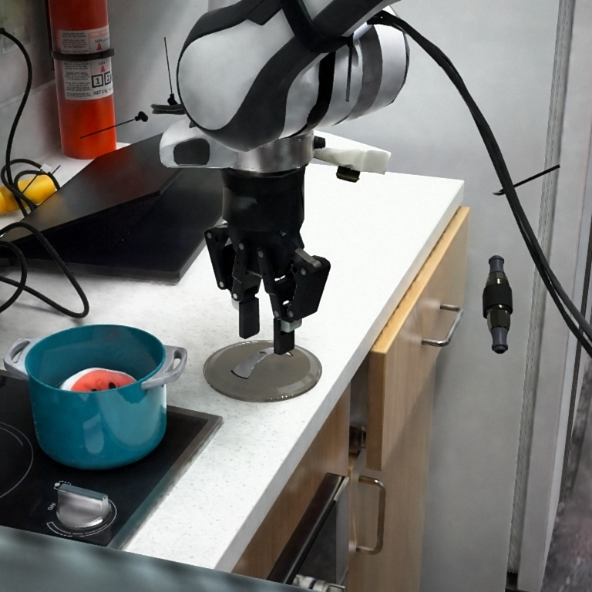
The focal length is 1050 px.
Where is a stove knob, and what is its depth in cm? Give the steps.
Pixel: (89, 507)
Edges: (57, 503), (109, 517)
Size in the image = √((109 - 57)² + (517 - 503)²) = 54 px
Actual size ≈ 4.1 cm
Distance = focal length × actual size / size in the image = 1050 × 4.1 / 54 = 79.7 cm
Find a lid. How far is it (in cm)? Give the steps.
Pixel: (247, 382)
Edges: (202, 371), (322, 371)
Size in the image = 322 - 202 = 120 px
Actual size ≈ 11.2 cm
Distance = focal length × actual size / size in the image = 1050 × 11.2 / 120 = 98.0 cm
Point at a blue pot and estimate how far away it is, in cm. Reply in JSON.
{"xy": [89, 432], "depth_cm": 82.2}
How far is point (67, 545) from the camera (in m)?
0.164
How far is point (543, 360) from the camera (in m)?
1.611
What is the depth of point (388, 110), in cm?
154.3
